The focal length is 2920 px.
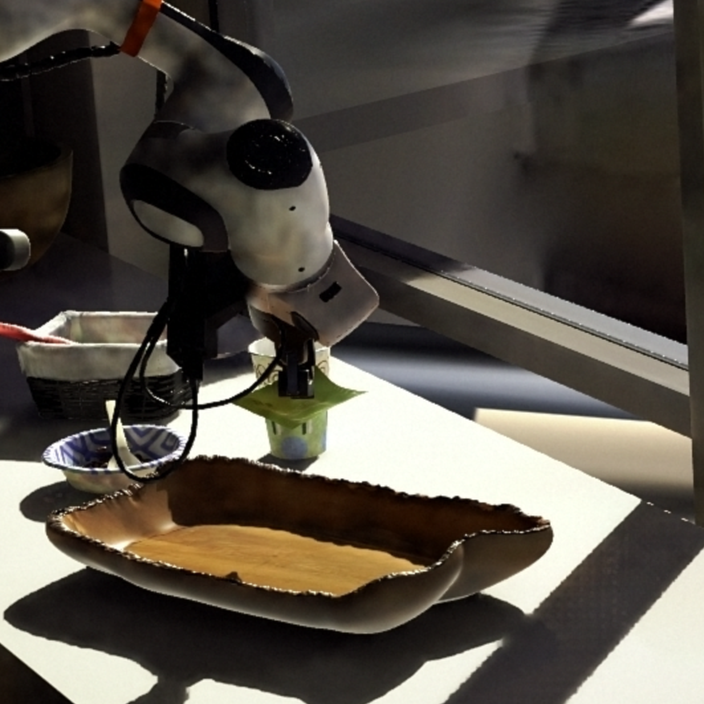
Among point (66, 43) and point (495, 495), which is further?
point (66, 43)

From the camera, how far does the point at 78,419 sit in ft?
10.500

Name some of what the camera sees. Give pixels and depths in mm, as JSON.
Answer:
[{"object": "green packet", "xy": [296, 416], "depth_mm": 2706}, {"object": "brown bowl", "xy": [219, 524], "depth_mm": 2772}]

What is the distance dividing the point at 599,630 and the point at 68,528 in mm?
509

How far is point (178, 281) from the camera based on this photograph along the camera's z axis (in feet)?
8.250

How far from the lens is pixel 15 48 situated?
2.403m

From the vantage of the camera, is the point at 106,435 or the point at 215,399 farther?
the point at 215,399

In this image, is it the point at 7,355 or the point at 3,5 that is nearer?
the point at 3,5

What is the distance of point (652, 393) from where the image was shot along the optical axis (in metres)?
2.995

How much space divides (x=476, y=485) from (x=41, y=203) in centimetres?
108.4

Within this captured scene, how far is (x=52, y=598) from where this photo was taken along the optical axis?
2662mm

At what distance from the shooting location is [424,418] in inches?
122.61

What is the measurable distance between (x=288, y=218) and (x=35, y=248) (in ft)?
4.835

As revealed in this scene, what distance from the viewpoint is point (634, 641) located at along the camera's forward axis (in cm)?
246.3

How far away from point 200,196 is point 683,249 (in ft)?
2.181

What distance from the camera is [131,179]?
242.9 centimetres

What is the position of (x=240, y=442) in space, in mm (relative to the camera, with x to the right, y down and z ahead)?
(-118, 95, 3079)

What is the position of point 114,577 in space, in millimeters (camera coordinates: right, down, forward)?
(-220, 209, 2705)
